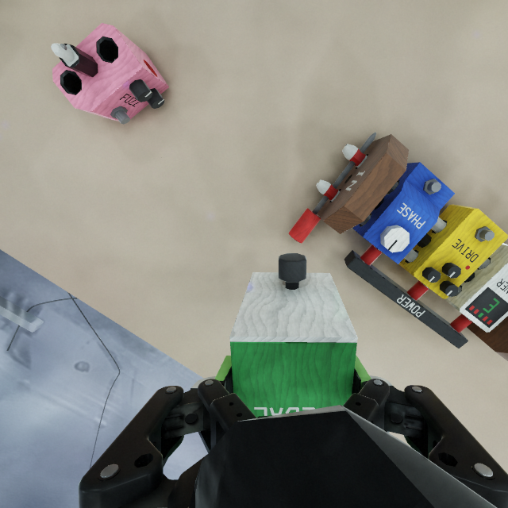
[request] Estimate the left/right move needed to align the gripper with the power bar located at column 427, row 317. Roughly is fine.
[reply] 16 centimeters right
[request] Tell the distance of the fingers tips to the blue pedal located at column 413, row 222. Roughly is fine.
[reply] 19 centimeters
[request] Please say whether the yellow pedal located at column 445, row 268 lies to the right of the robot's hand.
[reply] Yes
[request] Describe the move, relative to the hand, that would put the fingertips at the pink pedal located at column 109, row 82. Roughly is fine.
[reply] 17 centimeters left, 24 centimeters up, 5 centimeters forward
[request] Along the gripper's pointing direction, how far is the fingertip plane from the power bar? Roughly is fine.
[reply] 11 centimeters
